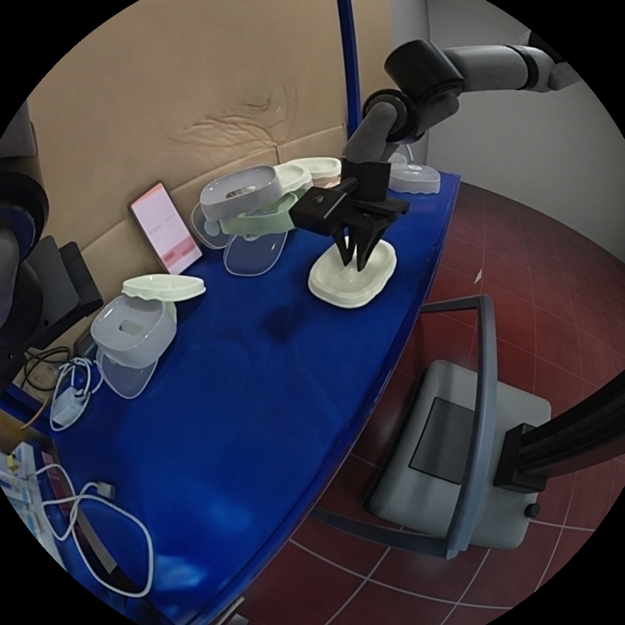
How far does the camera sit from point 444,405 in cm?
54.1

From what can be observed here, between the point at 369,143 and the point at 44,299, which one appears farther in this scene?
the point at 369,143

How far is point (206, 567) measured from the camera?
0.12 m

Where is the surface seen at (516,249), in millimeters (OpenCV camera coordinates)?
(1385, -430, 1234)

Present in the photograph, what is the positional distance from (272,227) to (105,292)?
29.6 cm

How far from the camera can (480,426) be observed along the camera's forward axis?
318 mm

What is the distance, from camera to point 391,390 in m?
0.80

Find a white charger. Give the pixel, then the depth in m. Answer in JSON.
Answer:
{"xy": [66, 406], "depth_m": 0.201}

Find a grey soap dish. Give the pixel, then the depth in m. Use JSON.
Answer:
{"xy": [255, 174], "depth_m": 0.371}

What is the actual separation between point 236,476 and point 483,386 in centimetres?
42.3

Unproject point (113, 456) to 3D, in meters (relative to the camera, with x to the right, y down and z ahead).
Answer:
(-0.237, 0.171, 0.189)

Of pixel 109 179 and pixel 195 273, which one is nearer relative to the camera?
pixel 109 179

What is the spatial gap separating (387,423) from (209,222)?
0.76m

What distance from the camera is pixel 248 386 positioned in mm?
245

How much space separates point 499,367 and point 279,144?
1.08 meters

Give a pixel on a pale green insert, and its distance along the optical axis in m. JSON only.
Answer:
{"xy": [183, 284], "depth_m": 0.345}

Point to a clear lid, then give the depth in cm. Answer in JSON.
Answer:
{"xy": [135, 382], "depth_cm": 23.4}

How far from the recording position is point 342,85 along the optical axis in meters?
0.56

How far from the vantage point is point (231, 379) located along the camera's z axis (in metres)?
0.25

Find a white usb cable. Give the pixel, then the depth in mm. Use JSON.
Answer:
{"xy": [109, 489], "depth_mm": 155}

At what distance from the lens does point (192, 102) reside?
27.8 centimetres

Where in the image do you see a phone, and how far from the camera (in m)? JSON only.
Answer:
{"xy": [165, 226], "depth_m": 0.338}

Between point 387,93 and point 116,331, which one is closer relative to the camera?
point 387,93
